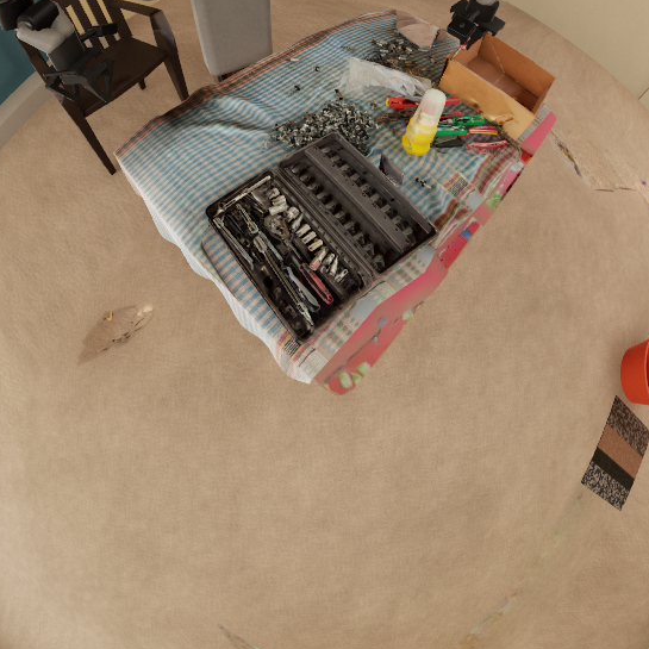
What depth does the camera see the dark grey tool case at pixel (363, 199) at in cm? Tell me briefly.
Approximately 47.8 cm.
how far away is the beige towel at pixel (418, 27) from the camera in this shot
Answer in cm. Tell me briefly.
About 58.2 cm.
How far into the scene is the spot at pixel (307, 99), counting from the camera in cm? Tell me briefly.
Roughly 55.4 cm.
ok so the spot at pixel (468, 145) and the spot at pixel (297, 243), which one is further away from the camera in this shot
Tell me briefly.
The spot at pixel (468, 145), by depth.
